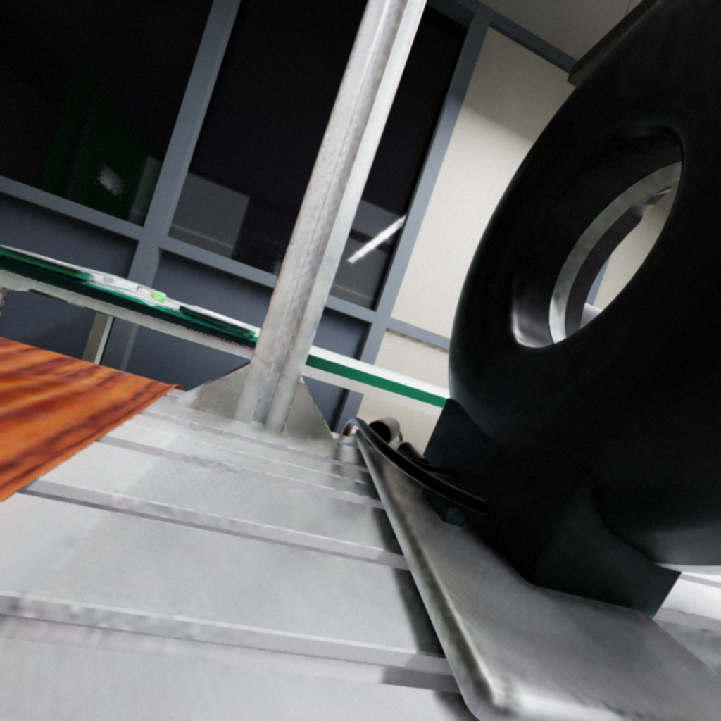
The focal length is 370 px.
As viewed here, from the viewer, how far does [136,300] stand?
85.5 cm

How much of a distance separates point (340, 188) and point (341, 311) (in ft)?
5.492

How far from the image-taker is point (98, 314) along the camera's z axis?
52.17 inches

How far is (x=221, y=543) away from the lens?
100 mm

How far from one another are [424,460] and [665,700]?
116 millimetres

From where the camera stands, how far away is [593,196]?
0.196m

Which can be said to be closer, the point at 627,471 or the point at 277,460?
the point at 627,471

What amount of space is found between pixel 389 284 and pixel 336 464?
1.774 meters

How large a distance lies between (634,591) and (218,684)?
0.130m

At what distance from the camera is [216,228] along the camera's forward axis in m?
1.810

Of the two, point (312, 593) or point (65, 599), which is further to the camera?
point (312, 593)

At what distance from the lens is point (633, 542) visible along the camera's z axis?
11.5 cm

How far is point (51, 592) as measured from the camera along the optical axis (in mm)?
70

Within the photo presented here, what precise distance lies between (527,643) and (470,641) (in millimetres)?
17

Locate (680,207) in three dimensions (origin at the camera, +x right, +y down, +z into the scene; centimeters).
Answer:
(9.6, -4.6, 11.0)

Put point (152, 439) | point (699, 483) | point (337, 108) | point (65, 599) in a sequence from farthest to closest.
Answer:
point (337, 108), point (152, 439), point (699, 483), point (65, 599)

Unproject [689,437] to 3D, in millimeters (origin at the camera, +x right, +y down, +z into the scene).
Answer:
(81, 19, 90)

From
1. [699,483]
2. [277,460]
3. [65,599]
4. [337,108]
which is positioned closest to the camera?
[65,599]

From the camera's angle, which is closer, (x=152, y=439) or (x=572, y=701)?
(x=572, y=701)

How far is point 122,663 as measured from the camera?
6.1 centimetres

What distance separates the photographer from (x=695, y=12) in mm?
127

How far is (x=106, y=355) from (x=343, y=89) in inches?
74.27

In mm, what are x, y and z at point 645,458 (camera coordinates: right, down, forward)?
(77, 26, 99)
